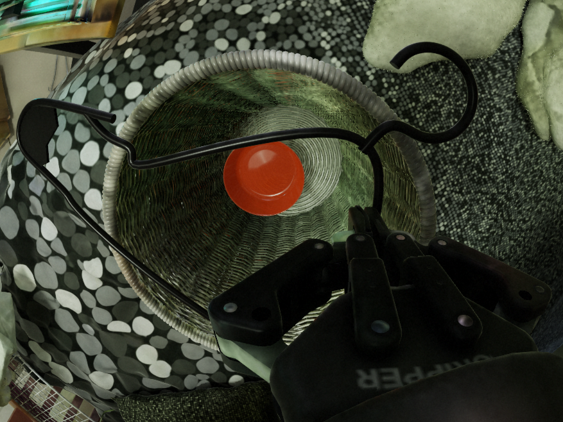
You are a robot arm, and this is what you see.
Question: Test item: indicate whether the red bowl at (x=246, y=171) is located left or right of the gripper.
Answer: left

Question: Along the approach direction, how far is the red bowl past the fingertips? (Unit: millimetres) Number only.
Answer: 289

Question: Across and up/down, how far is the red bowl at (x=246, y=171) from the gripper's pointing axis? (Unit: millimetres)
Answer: left 125, down 48

